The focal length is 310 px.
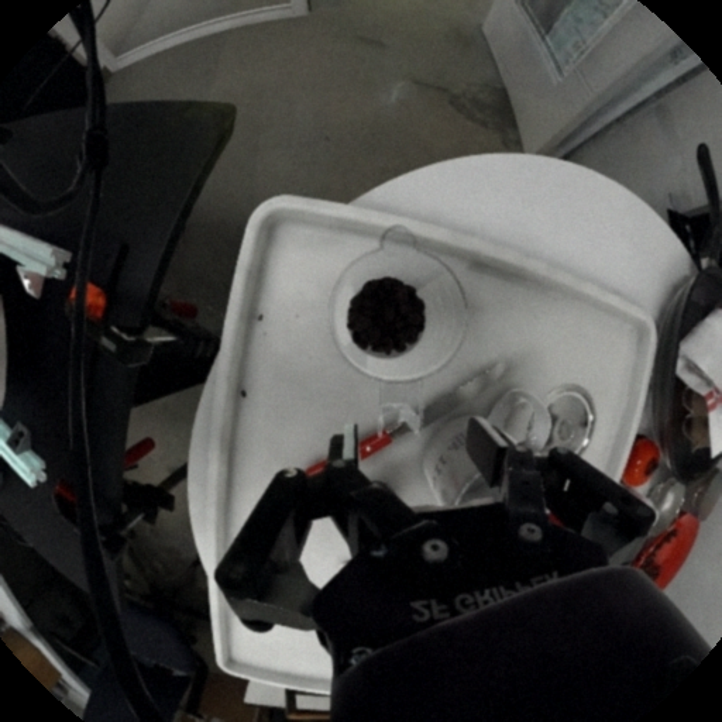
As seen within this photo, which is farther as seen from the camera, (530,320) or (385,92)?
(385,92)

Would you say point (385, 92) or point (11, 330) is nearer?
point (11, 330)

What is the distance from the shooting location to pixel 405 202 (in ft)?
0.85

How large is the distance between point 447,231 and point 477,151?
3.427 ft

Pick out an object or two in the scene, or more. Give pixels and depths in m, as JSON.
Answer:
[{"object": "clear container", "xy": [435, 278], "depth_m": 0.200}]

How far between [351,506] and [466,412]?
0.21 m

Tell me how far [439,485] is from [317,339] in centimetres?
15.3

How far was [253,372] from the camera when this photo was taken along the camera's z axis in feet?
0.87

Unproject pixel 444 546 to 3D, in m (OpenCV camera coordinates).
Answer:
(0.020, 0.043, 0.063)

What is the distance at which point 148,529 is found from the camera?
3.443 ft

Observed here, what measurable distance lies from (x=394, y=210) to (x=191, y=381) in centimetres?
42.8

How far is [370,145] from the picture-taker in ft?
3.04

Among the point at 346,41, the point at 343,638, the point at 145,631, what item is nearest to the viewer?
the point at 343,638

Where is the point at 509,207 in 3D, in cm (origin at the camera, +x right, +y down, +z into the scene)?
(14.7, -15.1, 26.0)

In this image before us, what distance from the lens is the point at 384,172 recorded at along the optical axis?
0.94 metres

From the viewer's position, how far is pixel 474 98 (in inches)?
35.72

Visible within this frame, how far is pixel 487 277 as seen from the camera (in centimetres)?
26.1

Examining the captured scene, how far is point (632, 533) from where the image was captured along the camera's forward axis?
63 millimetres
